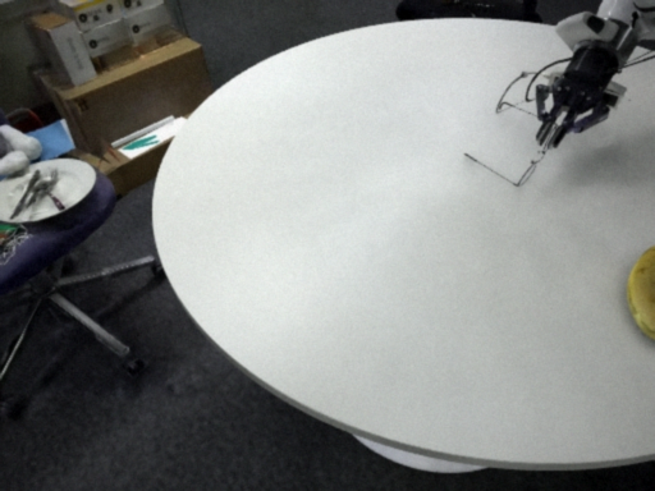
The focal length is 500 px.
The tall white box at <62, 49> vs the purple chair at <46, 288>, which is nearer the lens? The purple chair.
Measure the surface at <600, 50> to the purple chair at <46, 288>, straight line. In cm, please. 151.9 centimeters.
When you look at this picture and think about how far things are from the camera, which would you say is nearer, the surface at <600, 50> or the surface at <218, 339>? The surface at <218, 339>.
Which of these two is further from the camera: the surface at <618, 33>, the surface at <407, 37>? The surface at <407, 37>.
